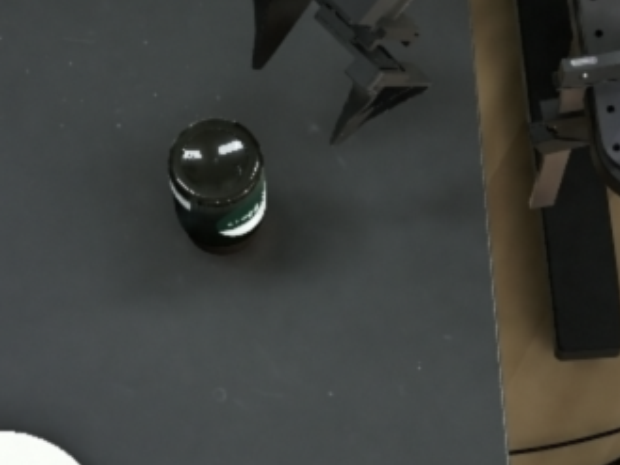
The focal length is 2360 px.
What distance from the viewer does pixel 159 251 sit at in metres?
1.67

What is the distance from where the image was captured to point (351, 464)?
1620 millimetres

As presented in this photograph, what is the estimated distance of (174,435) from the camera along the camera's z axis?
162.8 cm

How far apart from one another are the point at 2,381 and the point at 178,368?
12.2cm

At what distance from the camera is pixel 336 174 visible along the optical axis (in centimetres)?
169.3

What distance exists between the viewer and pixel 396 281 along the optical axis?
166.4 cm

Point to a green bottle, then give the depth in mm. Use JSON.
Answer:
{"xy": [215, 209], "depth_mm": 1572}

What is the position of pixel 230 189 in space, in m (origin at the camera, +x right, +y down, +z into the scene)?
(-0.052, -0.029, 1.566)

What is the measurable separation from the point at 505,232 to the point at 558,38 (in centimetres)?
21.5

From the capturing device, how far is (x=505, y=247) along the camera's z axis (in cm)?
245.2

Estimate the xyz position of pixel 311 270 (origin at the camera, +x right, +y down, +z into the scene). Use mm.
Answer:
(1, 27, 1668)

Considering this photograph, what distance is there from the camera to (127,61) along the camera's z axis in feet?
5.66

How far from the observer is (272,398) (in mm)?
1636
